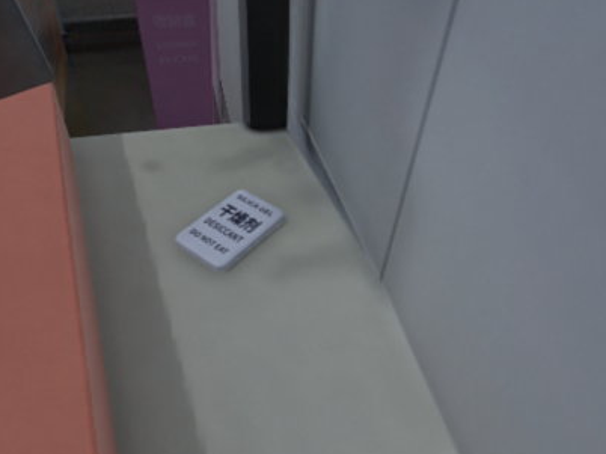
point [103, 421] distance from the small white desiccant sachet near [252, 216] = 11.2 cm
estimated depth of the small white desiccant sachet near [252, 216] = 23.4 cm
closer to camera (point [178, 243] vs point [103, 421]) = point [103, 421]
